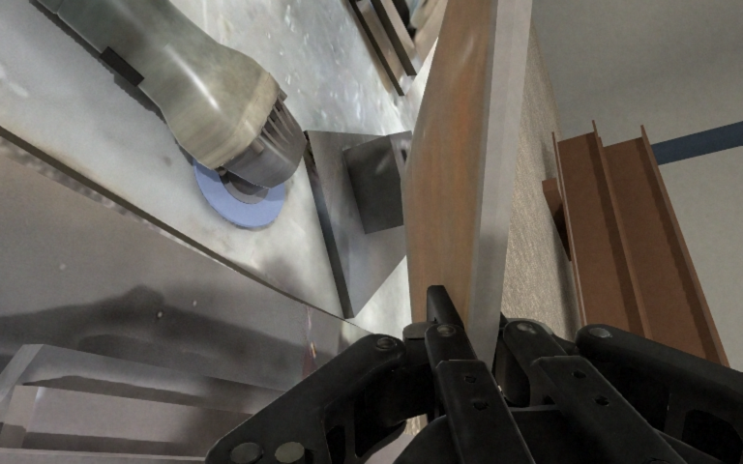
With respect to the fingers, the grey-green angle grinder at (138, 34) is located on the left.
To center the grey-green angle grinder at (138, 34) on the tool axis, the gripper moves 17 centimetres left and 12 centimetres up.
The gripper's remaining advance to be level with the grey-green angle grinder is 14 centimetres.
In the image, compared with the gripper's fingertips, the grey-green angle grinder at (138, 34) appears higher.
